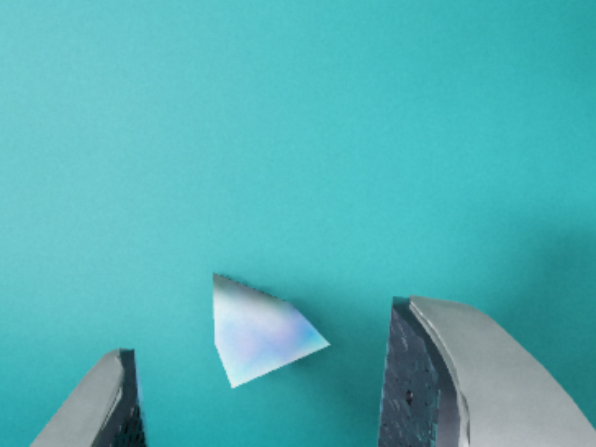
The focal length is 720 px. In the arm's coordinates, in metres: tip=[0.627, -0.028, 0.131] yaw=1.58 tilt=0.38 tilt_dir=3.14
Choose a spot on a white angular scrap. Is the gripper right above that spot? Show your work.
White angular scrap: pixel (282, 336)
Spot straight below the gripper: (262, 300)
Gap right in the picture ≈ 0.004 m
Gap up in the picture ≈ -0.009 m
Picture right, in the arm's axes = (cos(yaw), sin(yaw)) = (cos(1.58), sin(1.58)) = (-0.009, 1.000)
Picture up, in the arm's axes = (-sin(yaw), cos(yaw)) = (-1.000, -0.009)
Move = gap right × picture right + gap up × picture up = 0.004 × (-0.009, 1.000) + (-0.009) × (-1.000, -0.009) = (0.009, 0.004) m
New position = tip + move = (0.627, -0.028) + (0.009, 0.004) = (0.636, -0.024) m
Distance to move = √(0.009² + 0.004²) = 0.010 m
Lined up (within 0.02 m)? 0.010 < 0.02, so yes
